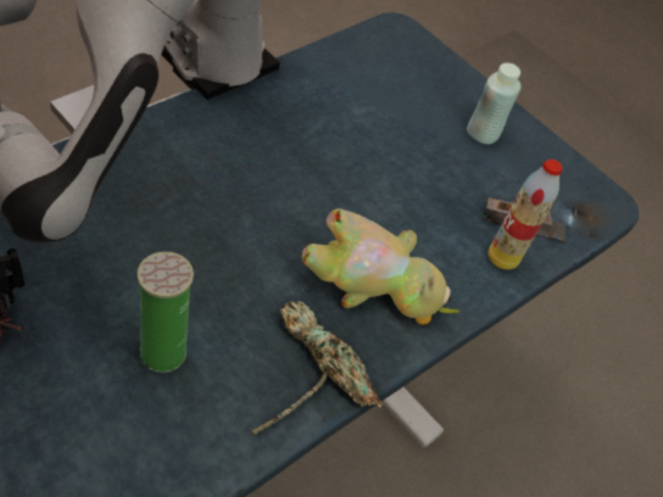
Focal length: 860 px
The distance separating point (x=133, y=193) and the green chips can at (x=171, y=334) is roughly 0.4 metres.
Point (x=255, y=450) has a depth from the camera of 1.2 metres.
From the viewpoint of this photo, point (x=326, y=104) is 1.6 metres away.
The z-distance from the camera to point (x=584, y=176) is 1.6 metres.
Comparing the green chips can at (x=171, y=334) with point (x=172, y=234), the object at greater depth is point (x=172, y=234).
